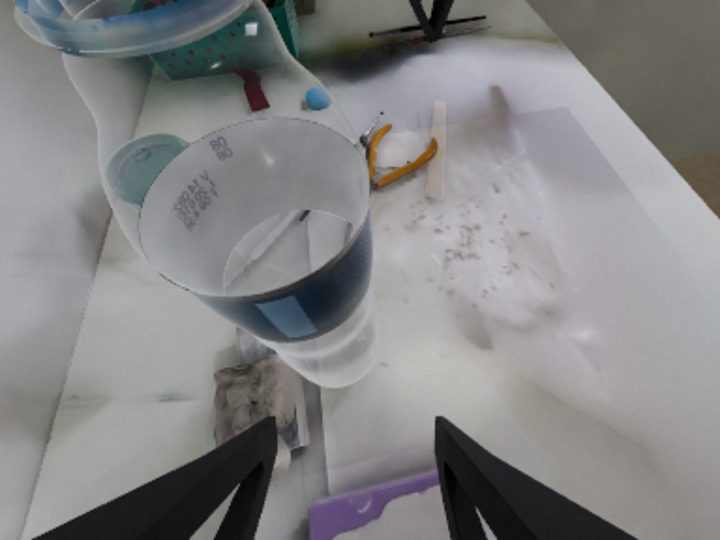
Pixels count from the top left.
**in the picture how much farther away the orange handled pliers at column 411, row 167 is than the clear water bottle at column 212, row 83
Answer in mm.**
Roughly 250 millimeters

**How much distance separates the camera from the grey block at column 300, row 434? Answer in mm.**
Roughly 189 millimeters

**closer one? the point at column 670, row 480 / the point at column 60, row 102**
The point at column 670, row 480

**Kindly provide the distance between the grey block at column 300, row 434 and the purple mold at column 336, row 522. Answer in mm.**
Roughly 49 millimeters

